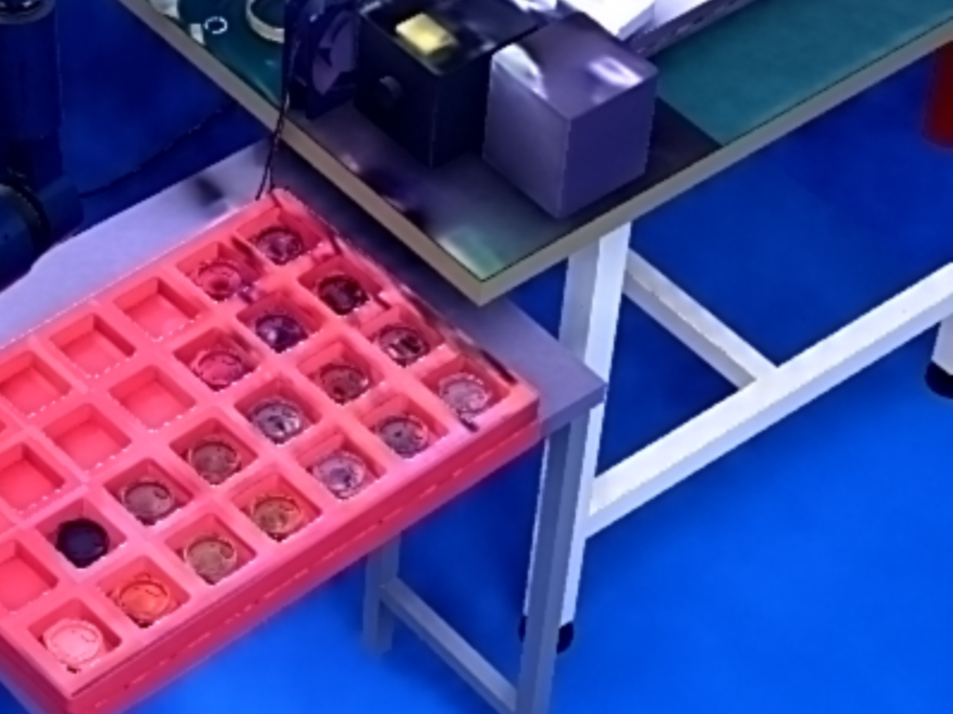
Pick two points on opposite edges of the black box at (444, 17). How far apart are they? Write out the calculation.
Actual span ≈ 14.8 cm
Endpoints: (358, 26), (520, 10)
Span in the image = √((520 − 358)² + (26 − 10)²) = 163 px
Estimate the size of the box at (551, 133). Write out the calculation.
Actual span ≈ 16.3 cm
Endpoints: (511, 183), (625, 43)
Span in the image = √((625 − 511)² + (183 − 43)²) = 181 px
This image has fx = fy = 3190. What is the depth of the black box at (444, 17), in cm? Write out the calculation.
Depth = focal length × actual span ÷ span in the image = 3190 × 14.8 ÷ 163 = 289.6 cm
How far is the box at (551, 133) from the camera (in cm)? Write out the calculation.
Depth = focal length × actual span ÷ span in the image = 3190 × 16.3 ÷ 181 = 287.3 cm
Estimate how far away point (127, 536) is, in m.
2.71
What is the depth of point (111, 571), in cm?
267.9
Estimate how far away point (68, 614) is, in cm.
266.8
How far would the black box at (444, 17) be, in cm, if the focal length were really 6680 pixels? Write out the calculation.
Depth = focal length × actual span ÷ span in the image = 6680 × 14.8 ÷ 163 = 606.5 cm
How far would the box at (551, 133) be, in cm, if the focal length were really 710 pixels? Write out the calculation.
Depth = focal length × actual span ÷ span in the image = 710 × 16.3 ÷ 181 = 63.9 cm
